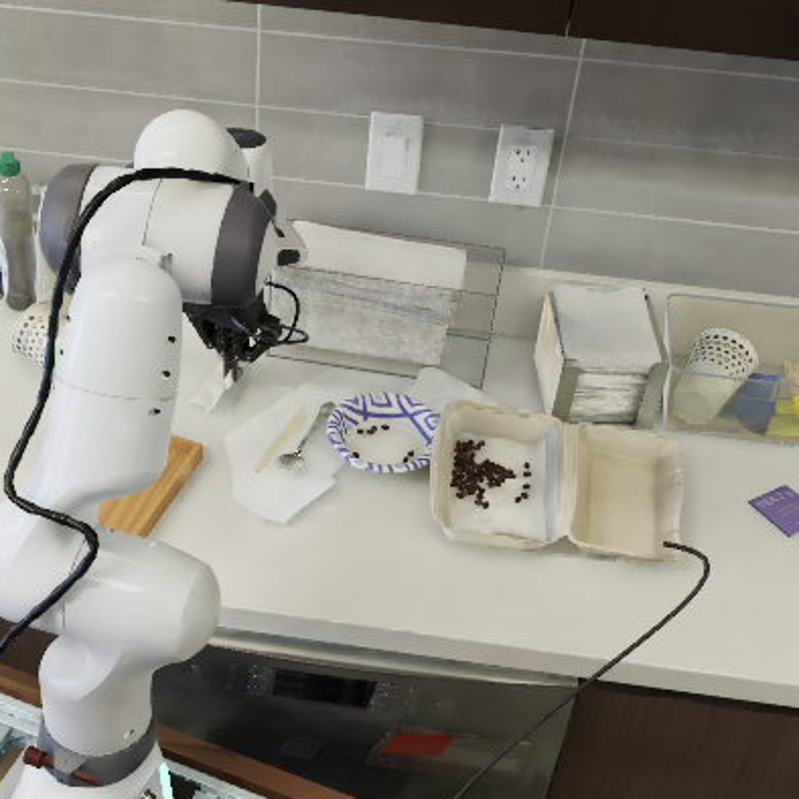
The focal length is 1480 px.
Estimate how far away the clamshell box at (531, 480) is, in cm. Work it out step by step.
Actual size ≈ 31.9 cm
Endpoints: (430, 467), (683, 500)
Size in pixels = sqrt((683 - 430)^2 + (500 - 467)^2) = 255 px
Depth = focal length * actual size / size in pixels = 1480 * 31.9 / 255 = 185.1 cm
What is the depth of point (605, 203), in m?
1.965
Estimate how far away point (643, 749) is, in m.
1.847
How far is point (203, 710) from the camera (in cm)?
190.1
